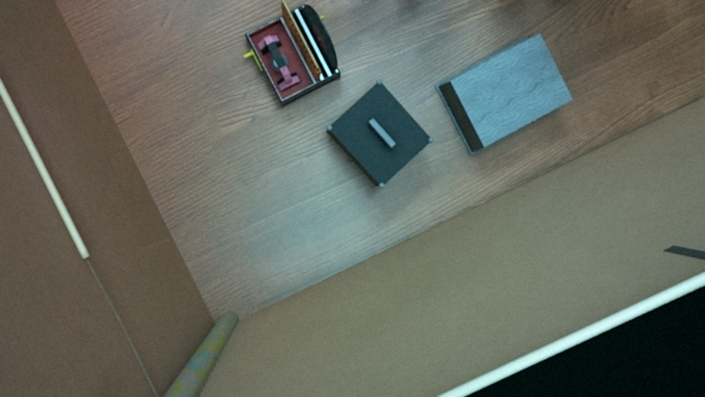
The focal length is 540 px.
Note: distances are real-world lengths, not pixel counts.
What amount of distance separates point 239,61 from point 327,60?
192 mm

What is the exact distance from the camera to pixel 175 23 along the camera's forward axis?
3.748ft

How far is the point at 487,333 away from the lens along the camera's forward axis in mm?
549

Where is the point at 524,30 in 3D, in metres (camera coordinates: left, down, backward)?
(-0.384, -0.374, -1.202)

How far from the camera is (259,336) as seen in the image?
96.1 centimetres

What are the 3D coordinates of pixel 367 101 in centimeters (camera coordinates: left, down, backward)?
(-3.1, -19.3, -107.5)

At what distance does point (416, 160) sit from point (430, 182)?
0.06 meters

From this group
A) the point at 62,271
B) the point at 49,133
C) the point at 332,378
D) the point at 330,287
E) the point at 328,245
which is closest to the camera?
the point at 332,378

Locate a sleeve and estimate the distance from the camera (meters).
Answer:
[286,18], 1.052 meters

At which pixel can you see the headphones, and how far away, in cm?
(266, 46), 111.2 cm

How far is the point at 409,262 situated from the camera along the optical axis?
98.5cm

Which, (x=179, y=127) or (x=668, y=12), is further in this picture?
(x=668, y=12)

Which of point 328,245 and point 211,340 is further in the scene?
point 328,245

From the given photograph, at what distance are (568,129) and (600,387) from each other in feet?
1.90

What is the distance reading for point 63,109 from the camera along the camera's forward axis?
899 millimetres

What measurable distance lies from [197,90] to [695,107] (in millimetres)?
1079

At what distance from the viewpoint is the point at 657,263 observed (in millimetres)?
529

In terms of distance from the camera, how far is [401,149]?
1.08 meters

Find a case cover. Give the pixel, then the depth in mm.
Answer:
[364,125], 1076 mm

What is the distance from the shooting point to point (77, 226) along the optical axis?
75.4cm
